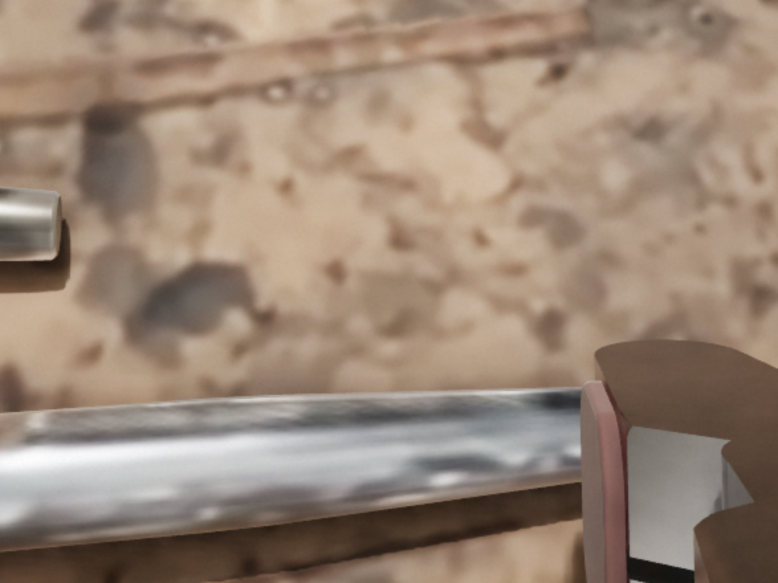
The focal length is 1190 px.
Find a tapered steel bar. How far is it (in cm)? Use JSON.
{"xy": [187, 452], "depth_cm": 18.3}
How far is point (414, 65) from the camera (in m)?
0.23
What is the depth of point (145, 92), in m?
0.23
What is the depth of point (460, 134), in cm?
23.1
